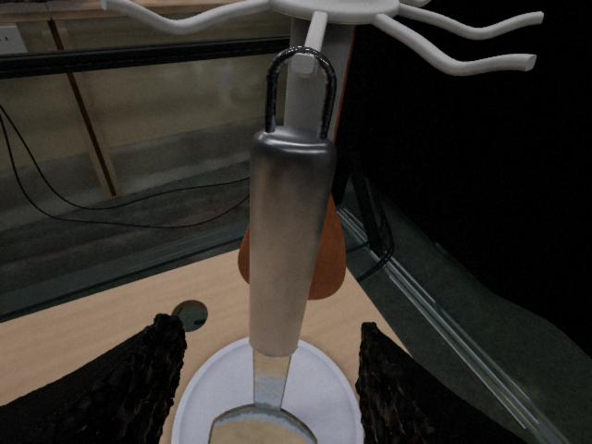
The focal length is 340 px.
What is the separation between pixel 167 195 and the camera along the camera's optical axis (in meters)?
1.52

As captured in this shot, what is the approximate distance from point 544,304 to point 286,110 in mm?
1452

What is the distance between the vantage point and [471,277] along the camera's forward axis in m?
1.36

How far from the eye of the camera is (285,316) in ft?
0.41

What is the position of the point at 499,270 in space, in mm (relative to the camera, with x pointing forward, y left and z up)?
(1263, -745, -178)

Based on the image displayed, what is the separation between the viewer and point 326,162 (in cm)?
8.0

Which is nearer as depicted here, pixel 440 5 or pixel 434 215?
pixel 440 5

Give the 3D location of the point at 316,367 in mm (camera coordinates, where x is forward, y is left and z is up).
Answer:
(430, -26, -182)

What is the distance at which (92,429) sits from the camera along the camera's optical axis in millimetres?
54

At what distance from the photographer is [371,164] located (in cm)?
166.8

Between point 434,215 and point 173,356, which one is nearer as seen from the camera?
point 173,356

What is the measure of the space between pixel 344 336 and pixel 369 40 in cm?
92.9

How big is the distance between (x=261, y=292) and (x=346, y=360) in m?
0.38

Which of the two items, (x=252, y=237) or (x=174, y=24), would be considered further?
(x=252, y=237)

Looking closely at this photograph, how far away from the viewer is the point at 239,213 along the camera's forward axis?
1.48 meters

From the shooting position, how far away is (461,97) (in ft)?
4.23

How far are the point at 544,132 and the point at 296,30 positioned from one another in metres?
1.26
